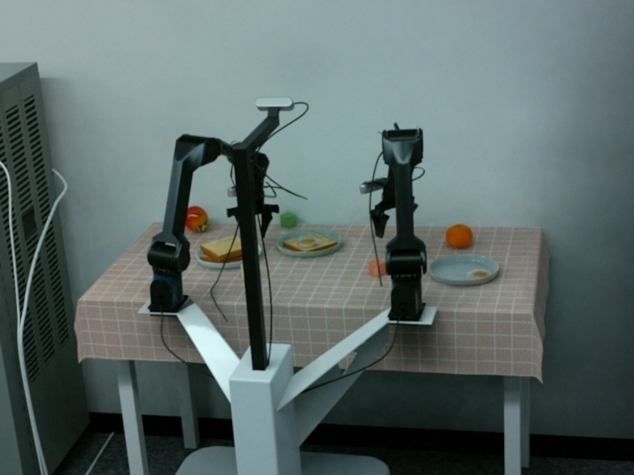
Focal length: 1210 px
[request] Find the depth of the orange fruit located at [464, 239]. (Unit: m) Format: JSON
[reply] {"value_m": 3.30}
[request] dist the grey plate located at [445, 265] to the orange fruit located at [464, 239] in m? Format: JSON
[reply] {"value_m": 0.13}
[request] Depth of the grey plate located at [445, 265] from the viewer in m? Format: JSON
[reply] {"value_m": 3.20}
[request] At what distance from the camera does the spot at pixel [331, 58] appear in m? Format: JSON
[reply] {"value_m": 3.40}
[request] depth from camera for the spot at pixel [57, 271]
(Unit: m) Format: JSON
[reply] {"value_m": 3.65}
